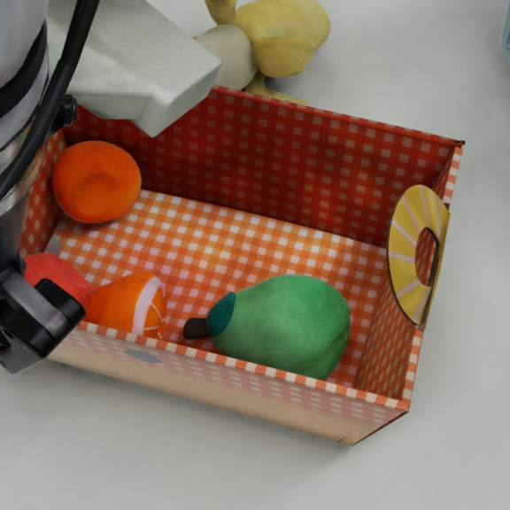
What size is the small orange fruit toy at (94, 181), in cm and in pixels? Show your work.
Physical size ≈ 5.4 cm
Endpoints: (52, 181), (141, 181)
Size in pixels = 141 − 52 = 89 px
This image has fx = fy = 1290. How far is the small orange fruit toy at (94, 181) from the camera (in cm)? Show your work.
Depth = focal length × physical size / size in pixels = 1290 × 5.4 / 89 = 78.3 cm
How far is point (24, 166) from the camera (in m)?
0.40
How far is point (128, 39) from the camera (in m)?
0.48
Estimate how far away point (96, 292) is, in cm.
72.3
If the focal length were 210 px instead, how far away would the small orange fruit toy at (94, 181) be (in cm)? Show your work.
Depth = focal length × physical size / size in pixels = 210 × 5.4 / 89 = 12.7 cm
